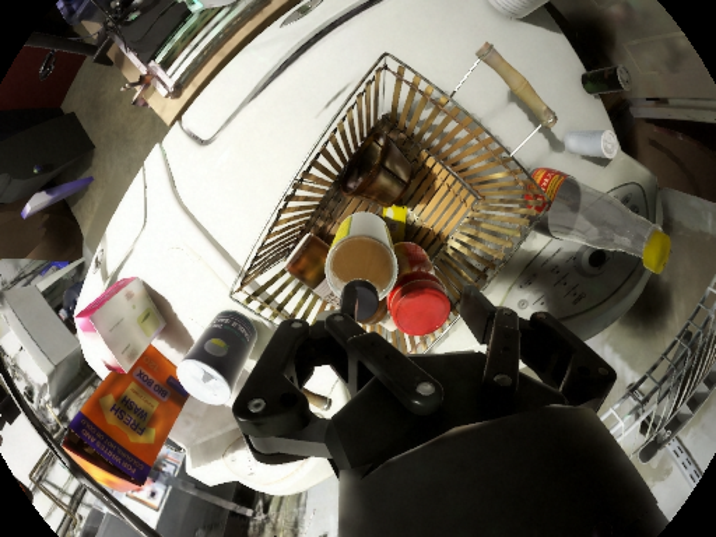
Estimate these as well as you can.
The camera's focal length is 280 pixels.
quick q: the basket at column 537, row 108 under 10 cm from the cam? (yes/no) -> no
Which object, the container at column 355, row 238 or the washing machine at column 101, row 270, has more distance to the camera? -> the washing machine
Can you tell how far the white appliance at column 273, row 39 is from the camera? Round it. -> around 31 cm
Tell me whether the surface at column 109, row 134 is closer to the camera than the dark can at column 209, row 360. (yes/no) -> no
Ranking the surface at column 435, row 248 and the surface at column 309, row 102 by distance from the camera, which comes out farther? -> the surface at column 435, row 248
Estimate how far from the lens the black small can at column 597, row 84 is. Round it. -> around 25 cm
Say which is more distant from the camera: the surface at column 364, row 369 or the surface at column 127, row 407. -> the surface at column 127, row 407
